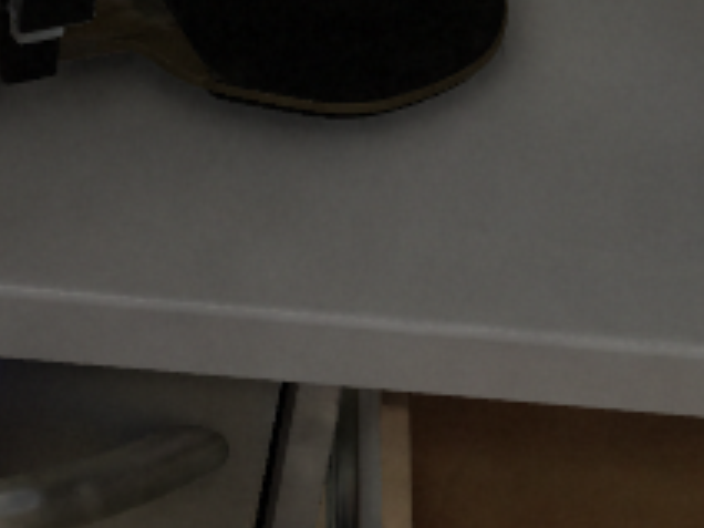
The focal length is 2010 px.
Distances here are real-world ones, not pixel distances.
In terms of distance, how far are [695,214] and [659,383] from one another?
0.076 m

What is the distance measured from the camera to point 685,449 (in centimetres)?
92.1

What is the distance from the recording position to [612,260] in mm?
763

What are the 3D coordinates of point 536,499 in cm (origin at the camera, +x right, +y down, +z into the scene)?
(8.2, 10.5, 88.9)

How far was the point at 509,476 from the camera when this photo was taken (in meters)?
0.897

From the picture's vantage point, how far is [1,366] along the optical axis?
2.489 ft

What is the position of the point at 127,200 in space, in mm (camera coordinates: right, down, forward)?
(-83, -23, 750)

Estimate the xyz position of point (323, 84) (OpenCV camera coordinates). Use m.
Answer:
(-0.011, -0.070, 0.789)

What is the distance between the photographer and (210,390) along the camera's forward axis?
2.520ft

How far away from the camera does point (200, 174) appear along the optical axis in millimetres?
765

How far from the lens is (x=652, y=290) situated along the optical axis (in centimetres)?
75.5

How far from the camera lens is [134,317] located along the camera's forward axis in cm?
72.3

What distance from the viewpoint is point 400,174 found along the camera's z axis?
0.780m

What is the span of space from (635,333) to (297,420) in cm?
16.7
